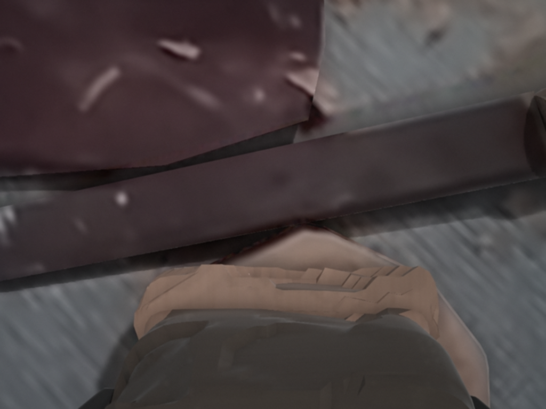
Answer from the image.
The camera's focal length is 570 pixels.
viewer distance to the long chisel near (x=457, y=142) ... 15.2 cm
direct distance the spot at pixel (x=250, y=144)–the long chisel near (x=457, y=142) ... 5.8 cm
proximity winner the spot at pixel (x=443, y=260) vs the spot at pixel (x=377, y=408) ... the spot at pixel (x=377, y=408)
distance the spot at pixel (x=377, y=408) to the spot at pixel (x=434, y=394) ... 0.9 cm
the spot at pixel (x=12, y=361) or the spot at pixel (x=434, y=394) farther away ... the spot at pixel (x=12, y=361)
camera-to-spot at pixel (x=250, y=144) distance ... 16.7 cm
